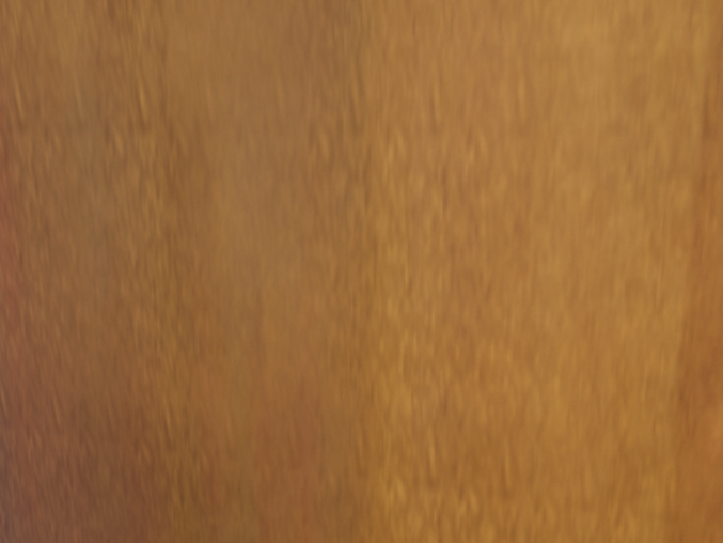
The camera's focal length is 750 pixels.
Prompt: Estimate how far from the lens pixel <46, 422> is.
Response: 0.286 m

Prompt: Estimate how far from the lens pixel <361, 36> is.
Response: 0.217 m

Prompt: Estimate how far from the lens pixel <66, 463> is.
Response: 0.288 m

